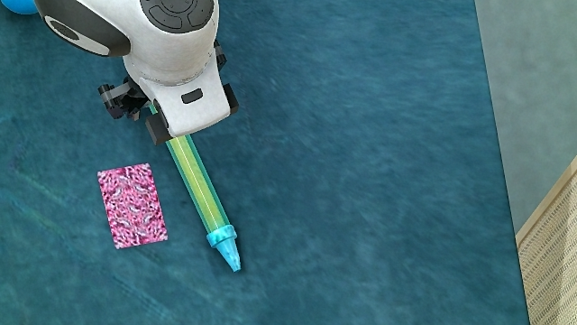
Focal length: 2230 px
(1) Check whether the distance from the camera to the pink patterned card seen at 133,195 is below 1 meter. Return a boolean.
Solution: false
(2) Would the spot at 115,236 be more than 6 meters from the camera in this shot? Return a boolean.
Solution: false
(3) What's the depth of the spot at 22,240 in this frame (m)? Digits only.
Solution: 2.37
(4) Depth estimate for the spot at 261,37, please. Answer in m. Digits only.
Solution: 2.45
(5) Report the point-to-point distance between the spot at 239,264 and the pink patterned card seen at 133,195. Answer in m. Digits only.
Solution: 0.14
(6) Checking: how far is the spot at 352,9 from my camera right now (m)? Digits only.
Solution: 2.47
